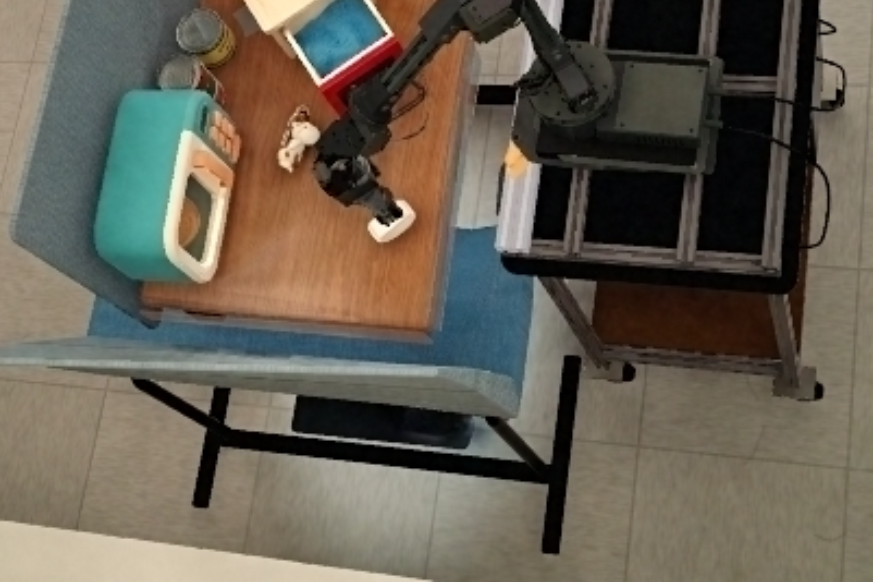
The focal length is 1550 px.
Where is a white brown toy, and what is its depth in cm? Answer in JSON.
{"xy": [308, 134], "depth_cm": 194.7}
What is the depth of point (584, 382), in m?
2.43
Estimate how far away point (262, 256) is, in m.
1.94
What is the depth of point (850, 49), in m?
2.50
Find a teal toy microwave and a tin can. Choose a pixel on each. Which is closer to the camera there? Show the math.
Teal toy microwave: at (164, 197), depth ≈ 183.2 cm
Tin can: at (205, 25), depth ≈ 202.2 cm
Comparison: 183.2 < 202.2
Answer: teal toy microwave
